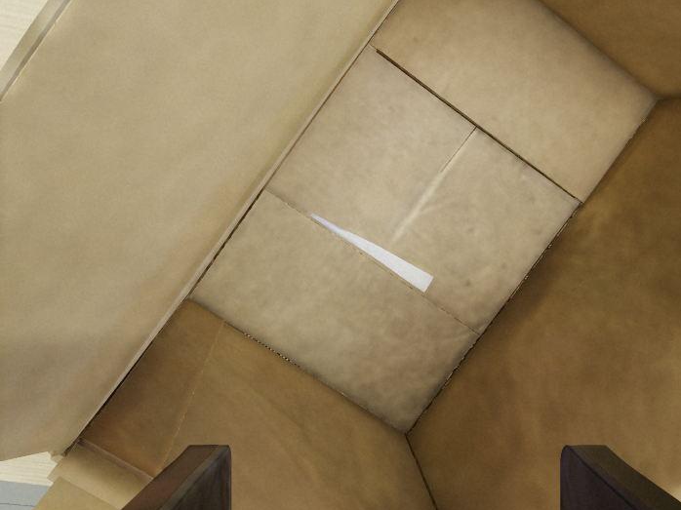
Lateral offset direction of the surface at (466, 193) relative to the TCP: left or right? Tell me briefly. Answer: Right, I think.
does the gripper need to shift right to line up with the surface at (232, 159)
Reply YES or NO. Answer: NO
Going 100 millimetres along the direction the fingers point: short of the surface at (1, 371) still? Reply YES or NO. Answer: NO
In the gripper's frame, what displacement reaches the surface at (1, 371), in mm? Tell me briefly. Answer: You'd move 103 millimetres left, 12 millimetres up and 51 millimetres forward.
